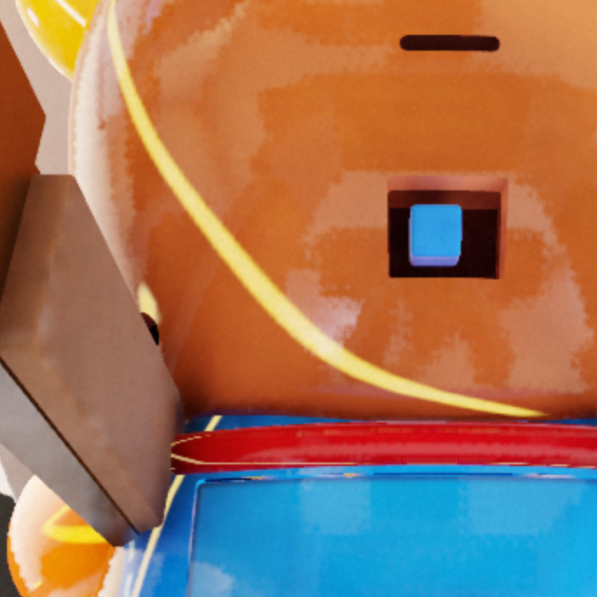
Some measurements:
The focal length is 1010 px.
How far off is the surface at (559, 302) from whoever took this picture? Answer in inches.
approx. 3.8 inches
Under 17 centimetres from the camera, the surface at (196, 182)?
yes
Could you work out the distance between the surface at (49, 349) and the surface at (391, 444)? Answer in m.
approx. 0.039 metres
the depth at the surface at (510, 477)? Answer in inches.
approx. 3.9 inches
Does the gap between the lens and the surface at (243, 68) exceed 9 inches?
no
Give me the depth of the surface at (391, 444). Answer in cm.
approx. 10.1 centimetres
